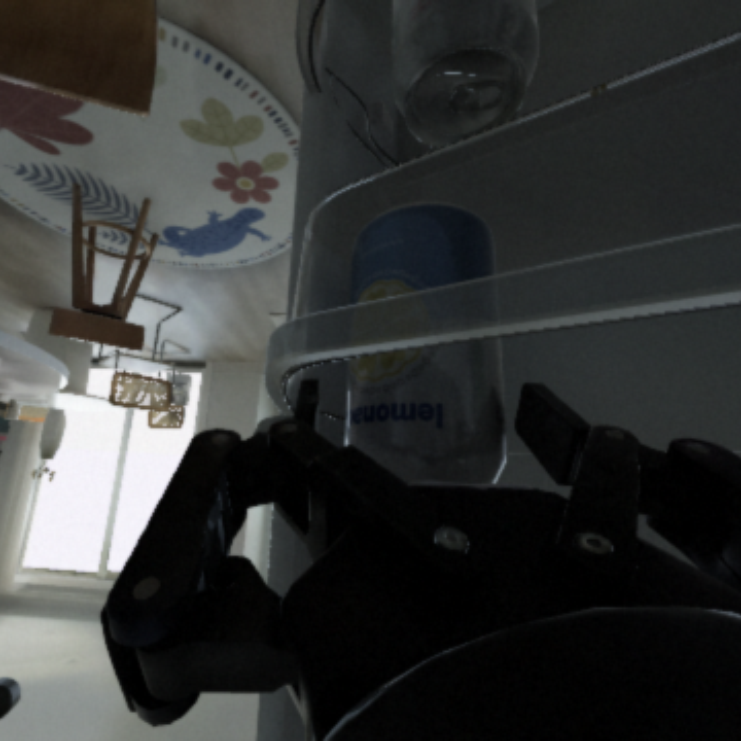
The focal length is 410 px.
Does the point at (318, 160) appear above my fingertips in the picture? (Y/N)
Y.
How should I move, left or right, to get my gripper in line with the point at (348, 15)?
Left, judging by the image.
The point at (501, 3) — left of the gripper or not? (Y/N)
N.
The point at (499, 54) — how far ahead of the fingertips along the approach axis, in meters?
Around 0.052 m to go.
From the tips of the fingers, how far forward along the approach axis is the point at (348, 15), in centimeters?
17.4 cm ahead.
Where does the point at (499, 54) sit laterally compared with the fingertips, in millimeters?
Best guess: 35 mm to the right.
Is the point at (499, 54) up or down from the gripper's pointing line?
It's up.
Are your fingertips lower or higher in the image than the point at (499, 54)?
The fingertips are lower in the image.
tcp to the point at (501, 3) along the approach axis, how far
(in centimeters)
Something like 4.9 cm.
